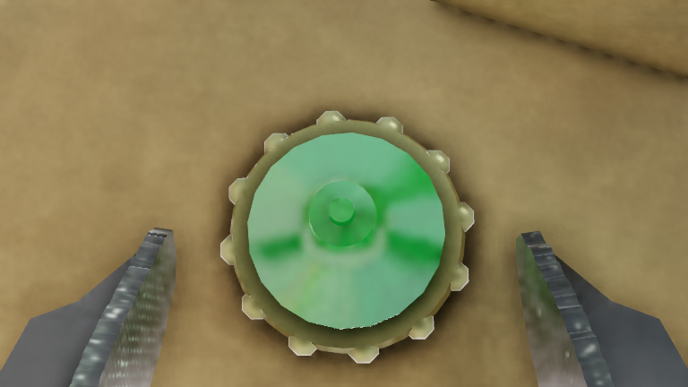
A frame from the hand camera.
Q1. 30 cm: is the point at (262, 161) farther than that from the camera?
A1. no

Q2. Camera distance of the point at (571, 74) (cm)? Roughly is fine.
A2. around 16 cm

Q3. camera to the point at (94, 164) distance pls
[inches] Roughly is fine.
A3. around 7 in

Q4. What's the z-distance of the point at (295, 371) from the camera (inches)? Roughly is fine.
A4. around 6 in

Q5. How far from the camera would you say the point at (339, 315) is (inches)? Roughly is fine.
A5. around 6 in

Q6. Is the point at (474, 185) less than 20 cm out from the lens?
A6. yes

